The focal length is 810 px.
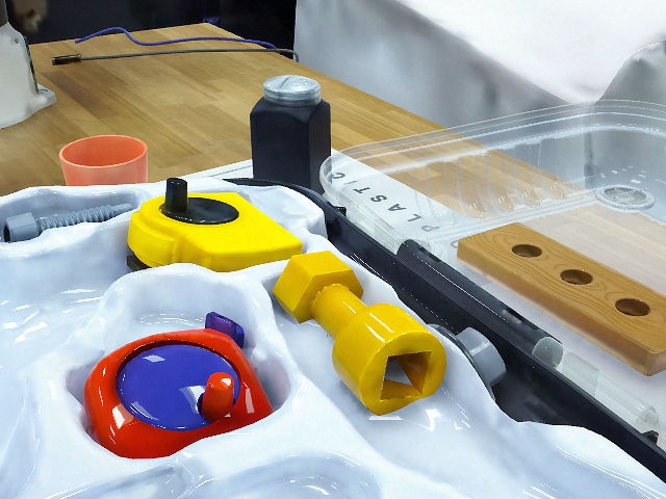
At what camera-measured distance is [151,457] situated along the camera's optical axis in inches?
8.45

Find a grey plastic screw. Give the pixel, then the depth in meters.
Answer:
[17,226], 0.304 meters

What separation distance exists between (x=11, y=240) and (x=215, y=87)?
748 mm

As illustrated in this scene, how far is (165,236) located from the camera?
302 mm

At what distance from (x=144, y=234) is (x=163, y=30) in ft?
3.472

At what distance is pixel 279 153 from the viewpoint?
0.439 metres

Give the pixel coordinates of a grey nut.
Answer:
(470,348)

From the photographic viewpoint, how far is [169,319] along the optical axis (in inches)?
11.24

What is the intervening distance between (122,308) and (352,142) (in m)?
0.603

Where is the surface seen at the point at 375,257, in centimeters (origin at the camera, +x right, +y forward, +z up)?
(1.7, 32.4, -0.3)

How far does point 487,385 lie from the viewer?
237 mm

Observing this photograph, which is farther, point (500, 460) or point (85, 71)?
point (85, 71)

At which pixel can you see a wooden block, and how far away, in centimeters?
[581, 285], 34.9 centimeters

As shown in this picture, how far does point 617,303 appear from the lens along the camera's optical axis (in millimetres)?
338

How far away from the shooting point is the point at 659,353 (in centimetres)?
30.5

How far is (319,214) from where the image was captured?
0.338m

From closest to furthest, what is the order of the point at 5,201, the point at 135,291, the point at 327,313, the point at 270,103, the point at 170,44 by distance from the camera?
the point at 327,313 < the point at 135,291 < the point at 5,201 < the point at 270,103 < the point at 170,44

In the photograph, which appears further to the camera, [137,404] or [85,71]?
[85,71]

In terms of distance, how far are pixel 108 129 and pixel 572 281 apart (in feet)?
2.115

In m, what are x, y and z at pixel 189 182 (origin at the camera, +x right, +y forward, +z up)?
(-0.063, 0.353, 0.029)
